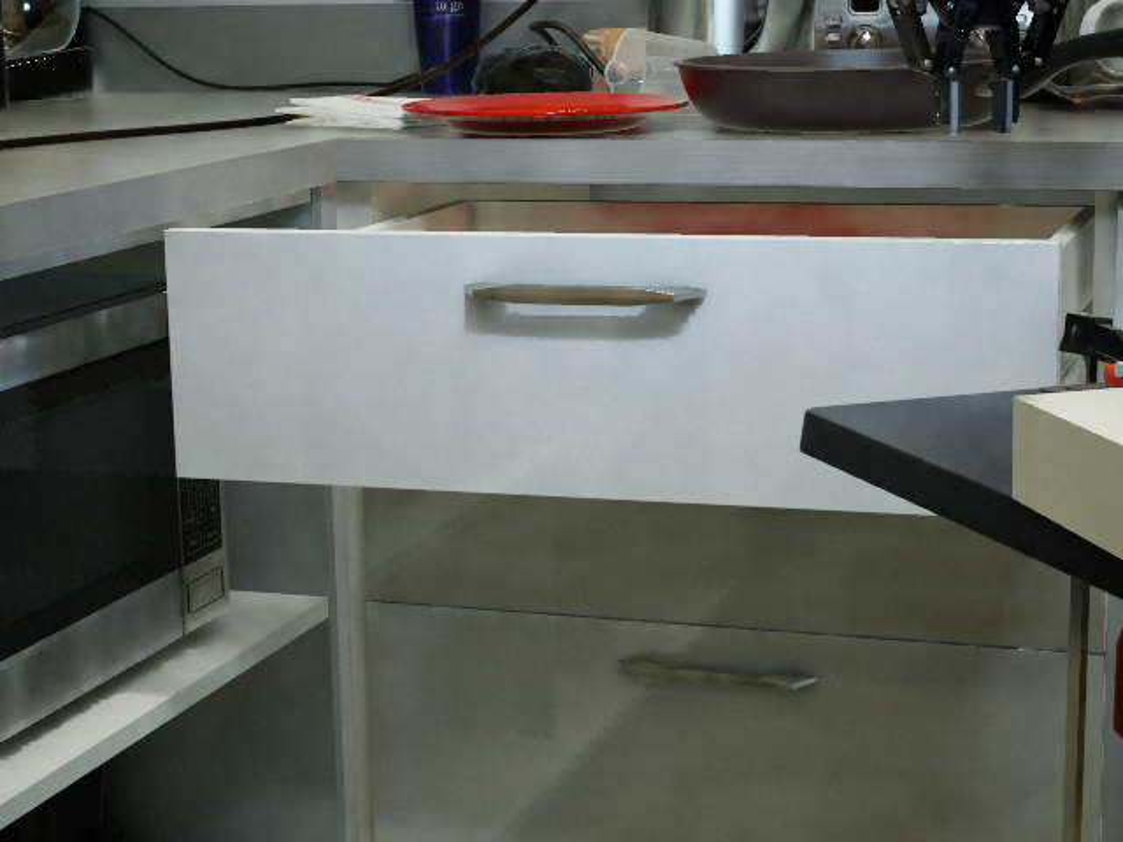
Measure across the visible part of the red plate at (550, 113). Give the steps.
True size ≈ 21.0 cm
Opposite edges: (410, 114), (652, 114)
Size in pixels = 652 − 410 = 242 px
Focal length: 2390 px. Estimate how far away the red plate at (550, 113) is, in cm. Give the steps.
Distance from the camera = focal length × true size ÷ size in pixels = 2390 × 21.0 ÷ 242 = 207.4 cm
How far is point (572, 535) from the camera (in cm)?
213.6
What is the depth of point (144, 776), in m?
2.293
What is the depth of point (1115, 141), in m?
1.898
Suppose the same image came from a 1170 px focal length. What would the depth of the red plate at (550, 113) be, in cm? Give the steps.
Distance from the camera = focal length × true size ÷ size in pixels = 1170 × 21.0 ÷ 242 = 101.5 cm
